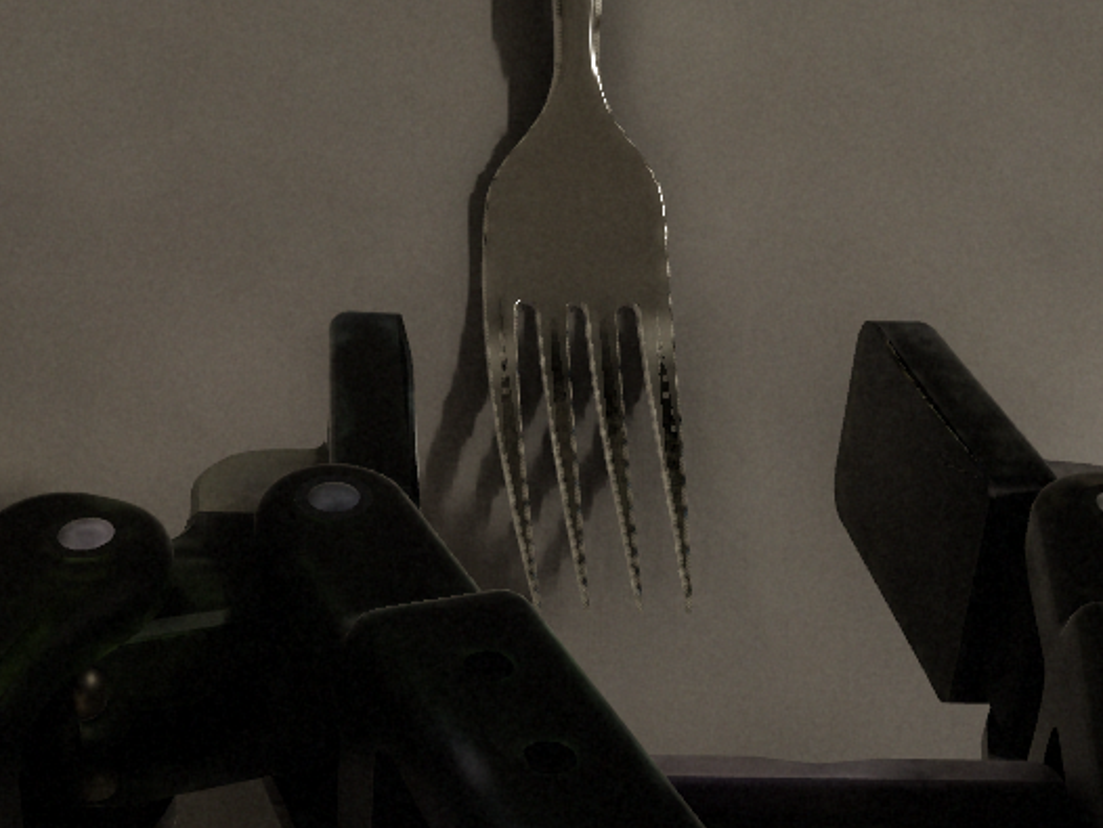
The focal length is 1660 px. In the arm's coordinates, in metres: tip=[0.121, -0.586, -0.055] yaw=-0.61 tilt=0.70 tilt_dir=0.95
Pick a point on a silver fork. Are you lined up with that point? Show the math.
Silver fork: at (611, 231)
Going straight down, the gripper lands at: (573, 456)
Error right in the picture ≈ 0.008 m
Error up in the picture ≈ 0.032 m
Picture right, in the arm's axes = (cos(yaw), sin(yaw)) = (cos(-0.61), sin(-0.61)) = (0.820, -0.573)
Picture up, in the arm's axes = (-sin(yaw), cos(yaw)) = (0.573, 0.820)
Move = error right · picture right + error up · picture up = 0.008 · (0.820, -0.573) + 0.032 · (0.573, 0.820) = (0.025, 0.022) m
Goal = tip + move = (0.121, -0.586) + (0.025, 0.022) = (0.146, -0.564) m
Distance to move = √(0.025² + 0.022²) = 0.033 m
Lined up (within 0.02 m)? 0.033 ≥ 0.02, so no
